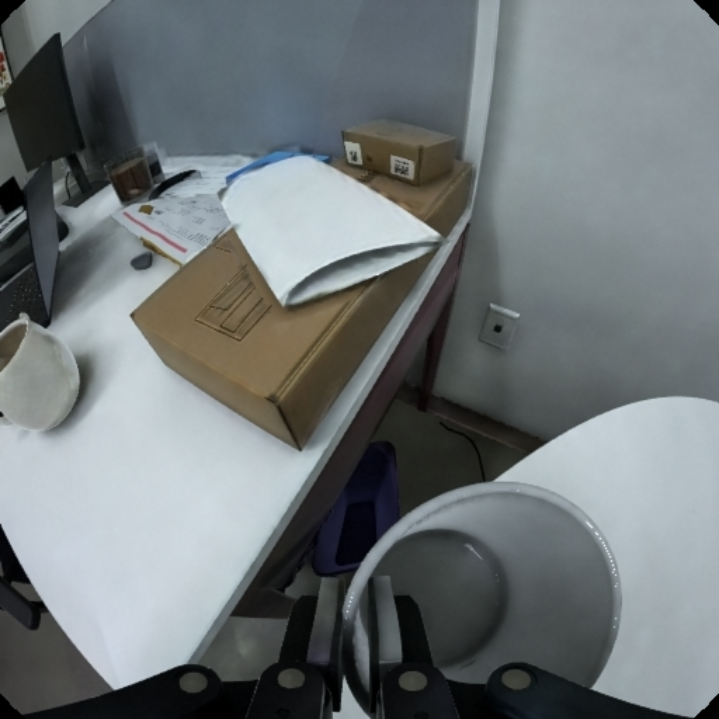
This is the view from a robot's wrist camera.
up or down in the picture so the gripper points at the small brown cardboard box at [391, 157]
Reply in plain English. Should be up.
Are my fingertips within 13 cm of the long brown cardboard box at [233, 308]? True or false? false
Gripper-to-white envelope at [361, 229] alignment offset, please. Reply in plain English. 0.3 cm to the right and 18.6 cm up, roughly.
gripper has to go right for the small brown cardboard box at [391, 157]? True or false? true
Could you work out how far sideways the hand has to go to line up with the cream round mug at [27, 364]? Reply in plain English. 32.4 cm to the left, approximately.
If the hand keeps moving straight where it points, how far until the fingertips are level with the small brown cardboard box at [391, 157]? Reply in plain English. Something like 26.0 cm.
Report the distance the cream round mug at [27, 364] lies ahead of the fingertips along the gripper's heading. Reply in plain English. The cream round mug at [27, 364] is 12.9 cm ahead.
